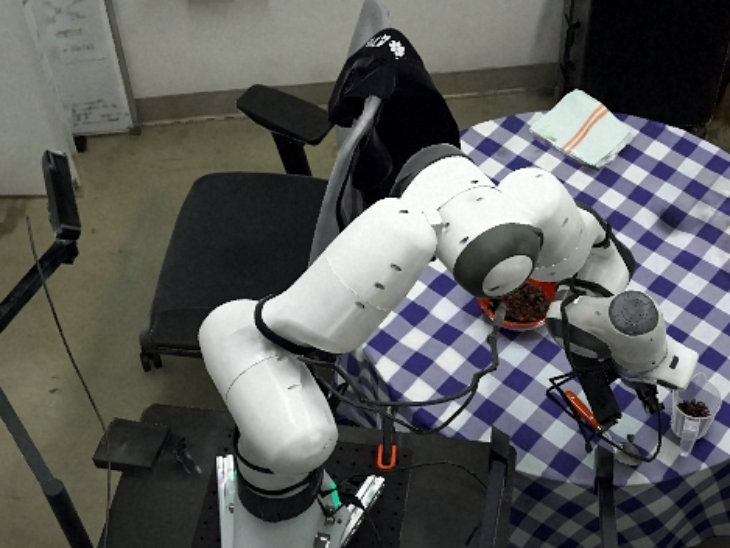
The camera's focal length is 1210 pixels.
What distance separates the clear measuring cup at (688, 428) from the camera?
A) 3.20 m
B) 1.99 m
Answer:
B
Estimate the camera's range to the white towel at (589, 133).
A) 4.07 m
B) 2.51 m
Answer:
B
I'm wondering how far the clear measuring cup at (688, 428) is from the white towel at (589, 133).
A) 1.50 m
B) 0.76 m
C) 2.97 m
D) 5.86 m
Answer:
B
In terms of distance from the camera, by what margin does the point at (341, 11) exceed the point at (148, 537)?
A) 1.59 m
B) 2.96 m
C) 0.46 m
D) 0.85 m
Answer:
A
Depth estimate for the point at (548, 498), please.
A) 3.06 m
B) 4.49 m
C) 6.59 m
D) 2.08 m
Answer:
D
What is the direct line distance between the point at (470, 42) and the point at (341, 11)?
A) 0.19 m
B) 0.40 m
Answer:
B
